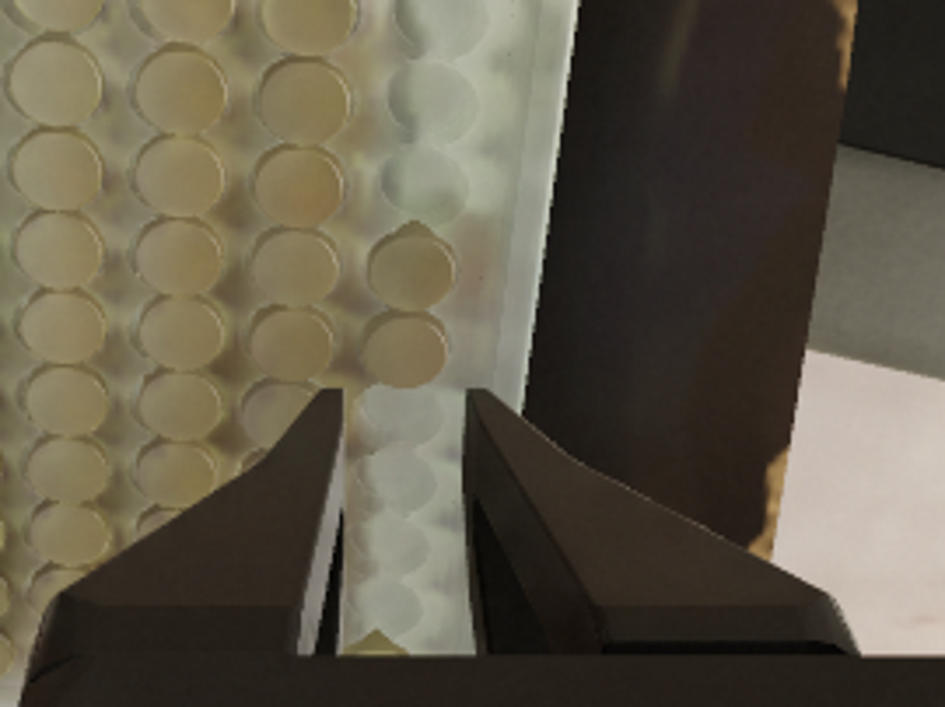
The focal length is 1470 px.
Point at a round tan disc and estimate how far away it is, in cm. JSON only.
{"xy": [393, 358], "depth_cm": 19.4}
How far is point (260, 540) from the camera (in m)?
0.123
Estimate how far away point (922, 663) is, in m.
0.103
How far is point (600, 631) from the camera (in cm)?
10.6
